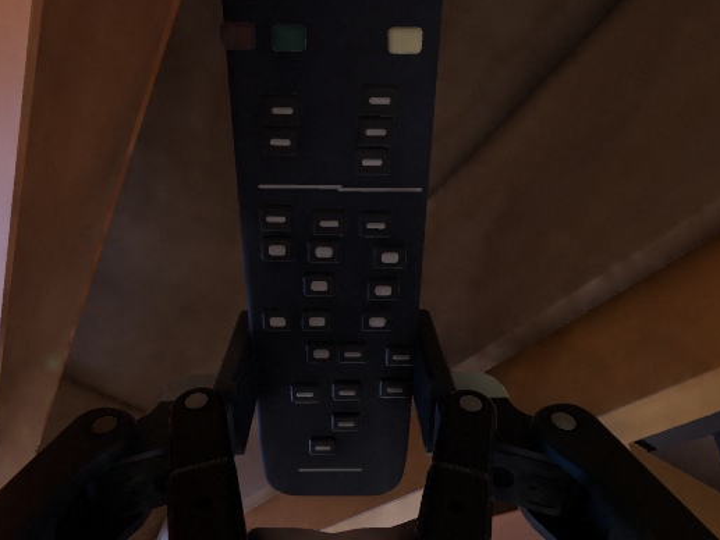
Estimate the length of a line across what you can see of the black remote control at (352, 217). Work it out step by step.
Real size: about 4.5 cm
Edges: (239, 217), (426, 217)
Size in the image = 426 - 239 = 187 px
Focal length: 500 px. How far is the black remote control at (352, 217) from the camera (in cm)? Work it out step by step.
Depth = focal length * real size / size in the image = 500 * 4.5 / 187 = 12.0 cm
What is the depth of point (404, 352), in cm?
13.6
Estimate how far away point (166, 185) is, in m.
0.349
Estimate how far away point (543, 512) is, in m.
0.108
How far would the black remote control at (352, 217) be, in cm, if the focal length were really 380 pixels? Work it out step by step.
Depth = focal length * real size / size in the image = 380 * 4.5 / 187 = 9.1 cm
